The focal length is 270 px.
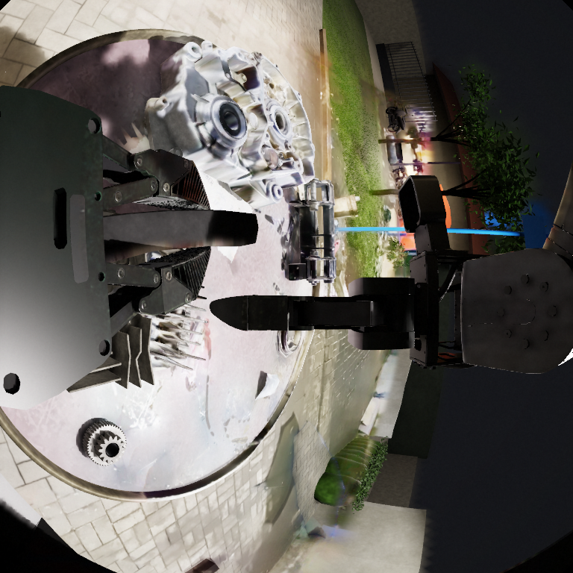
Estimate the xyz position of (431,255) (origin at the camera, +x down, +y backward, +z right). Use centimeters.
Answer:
(-2.6, -21.0, 12.4)

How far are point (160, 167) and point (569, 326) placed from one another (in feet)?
0.740

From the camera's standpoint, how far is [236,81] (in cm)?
22.2

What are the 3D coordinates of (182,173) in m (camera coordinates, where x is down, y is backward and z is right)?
(-0.063, -0.137, -0.058)

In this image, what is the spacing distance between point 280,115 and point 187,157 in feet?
0.554

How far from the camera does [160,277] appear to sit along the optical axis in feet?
0.416

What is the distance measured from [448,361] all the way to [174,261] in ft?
0.744

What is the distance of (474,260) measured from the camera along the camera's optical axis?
164 millimetres

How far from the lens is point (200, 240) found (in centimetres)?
17.6

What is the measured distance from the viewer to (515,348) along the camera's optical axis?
0.406ft

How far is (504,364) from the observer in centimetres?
13.2

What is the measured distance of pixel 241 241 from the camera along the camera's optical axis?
0.209 m

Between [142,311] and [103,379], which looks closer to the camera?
[142,311]

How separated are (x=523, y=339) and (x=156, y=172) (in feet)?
0.717

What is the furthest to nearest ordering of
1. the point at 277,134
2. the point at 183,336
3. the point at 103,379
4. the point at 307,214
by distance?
the point at 307,214
the point at 277,134
the point at 183,336
the point at 103,379

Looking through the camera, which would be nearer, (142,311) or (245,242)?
(142,311)

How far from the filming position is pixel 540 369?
0.105 metres
